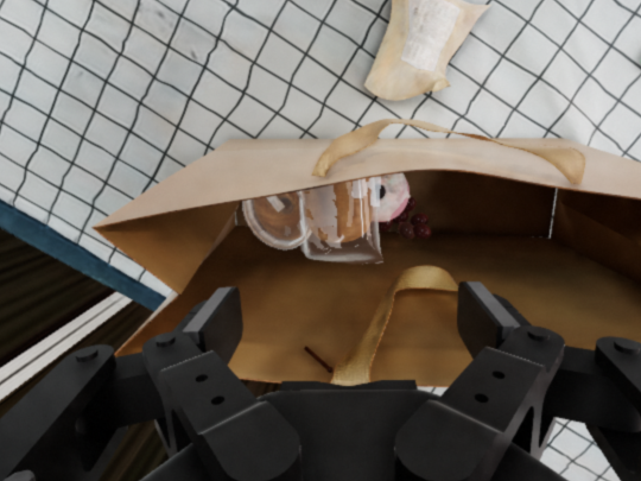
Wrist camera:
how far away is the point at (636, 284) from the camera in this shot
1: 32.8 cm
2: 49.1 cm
1
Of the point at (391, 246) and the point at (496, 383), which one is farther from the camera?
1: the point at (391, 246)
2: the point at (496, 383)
1
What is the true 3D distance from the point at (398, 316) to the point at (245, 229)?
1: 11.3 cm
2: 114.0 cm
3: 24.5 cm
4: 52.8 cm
3
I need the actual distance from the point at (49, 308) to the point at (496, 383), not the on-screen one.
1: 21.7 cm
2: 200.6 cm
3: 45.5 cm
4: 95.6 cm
4
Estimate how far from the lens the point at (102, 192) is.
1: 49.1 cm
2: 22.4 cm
1
